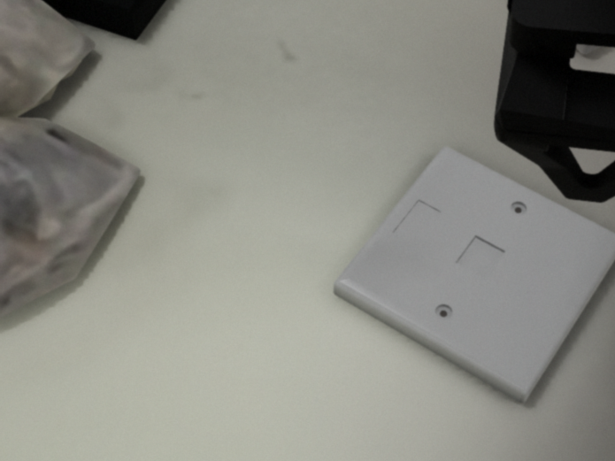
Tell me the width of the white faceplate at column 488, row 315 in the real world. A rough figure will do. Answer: 9cm
